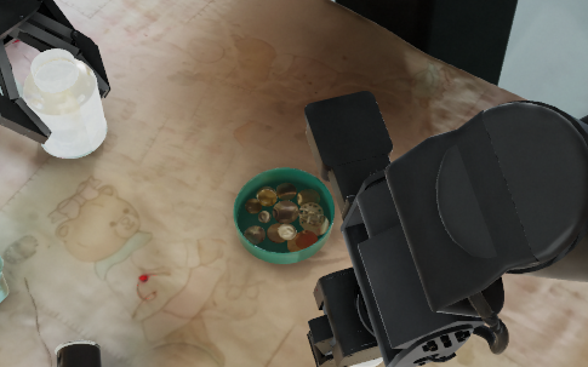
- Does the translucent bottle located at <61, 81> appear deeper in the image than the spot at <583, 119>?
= yes
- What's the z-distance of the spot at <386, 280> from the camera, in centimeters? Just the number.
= 53.5
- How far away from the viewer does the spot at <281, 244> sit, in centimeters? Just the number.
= 85.7
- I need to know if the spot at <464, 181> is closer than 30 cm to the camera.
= no
